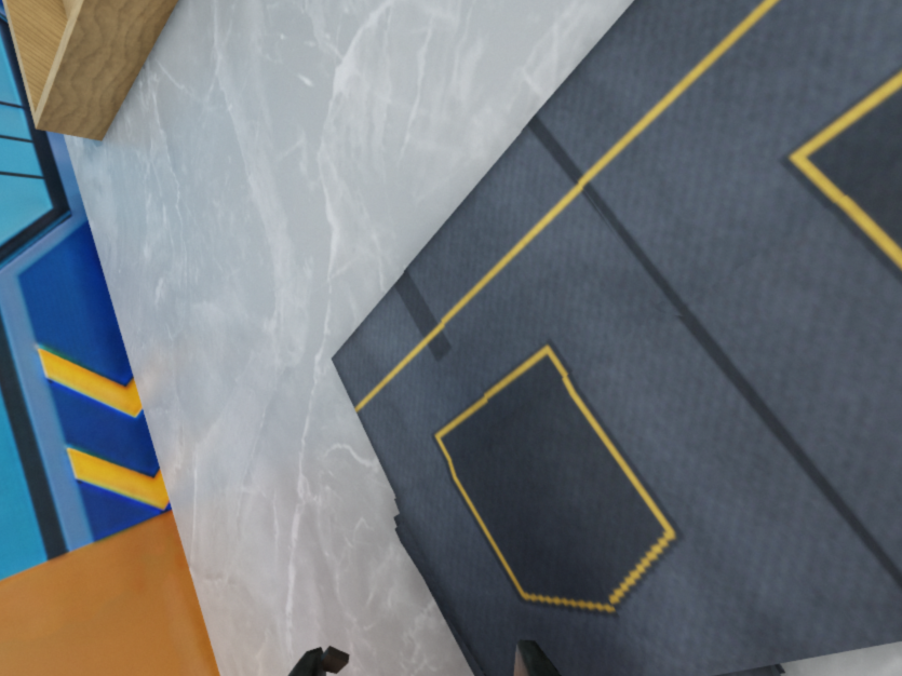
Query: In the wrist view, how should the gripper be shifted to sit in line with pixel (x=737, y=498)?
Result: Right 8.1 centimeters, up 1.1 centimeters.
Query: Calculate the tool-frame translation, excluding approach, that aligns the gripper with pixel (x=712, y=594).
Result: Right 7.8 centimeters, down 1.8 centimeters.
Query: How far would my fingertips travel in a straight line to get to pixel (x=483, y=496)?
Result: 8.0 centimeters.
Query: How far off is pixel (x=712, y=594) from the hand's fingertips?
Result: 8.4 centimeters.
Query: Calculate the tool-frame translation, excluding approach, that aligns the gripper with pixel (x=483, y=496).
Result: Right 2.1 centimeters, down 1.9 centimeters.
